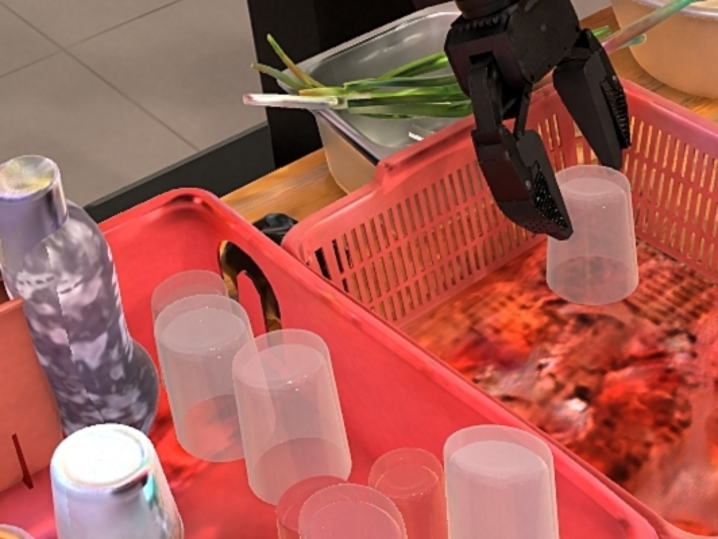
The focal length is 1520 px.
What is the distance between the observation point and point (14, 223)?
862mm

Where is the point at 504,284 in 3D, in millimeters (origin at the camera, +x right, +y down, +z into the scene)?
(105, 11, 1100)

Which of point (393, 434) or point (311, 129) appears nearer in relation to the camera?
point (393, 434)

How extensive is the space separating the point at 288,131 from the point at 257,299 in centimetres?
70.9

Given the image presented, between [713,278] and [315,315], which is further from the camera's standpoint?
[713,278]

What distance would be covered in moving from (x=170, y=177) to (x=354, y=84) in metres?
0.787

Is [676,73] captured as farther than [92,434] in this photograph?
Yes

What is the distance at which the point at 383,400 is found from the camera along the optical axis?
3.049ft

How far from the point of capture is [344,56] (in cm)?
119.5

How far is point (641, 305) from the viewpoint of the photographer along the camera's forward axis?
1066mm

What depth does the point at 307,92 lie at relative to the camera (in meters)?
1.136

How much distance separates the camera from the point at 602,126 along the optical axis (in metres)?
1.056

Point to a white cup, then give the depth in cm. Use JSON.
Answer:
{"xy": [114, 507], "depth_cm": 88.3}

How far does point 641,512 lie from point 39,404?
38.8 cm

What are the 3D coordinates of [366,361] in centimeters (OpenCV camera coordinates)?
(0.5, 5.6, 92.5)

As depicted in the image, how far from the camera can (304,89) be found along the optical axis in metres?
1.146

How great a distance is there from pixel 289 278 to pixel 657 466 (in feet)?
0.847

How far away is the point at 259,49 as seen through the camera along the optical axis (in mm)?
1675
